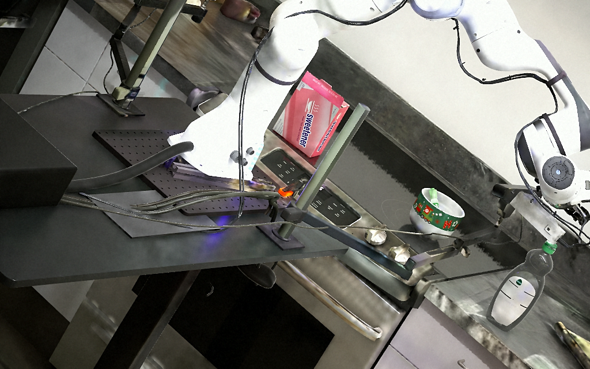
the maroon package @ (230, 8) distance from viewpoint (metres): 5.6
the surface at (157, 364) distance from lens (metres): 5.2
range the pink sweetener box @ (307, 109) to the maroon package @ (230, 8) (metres): 0.7
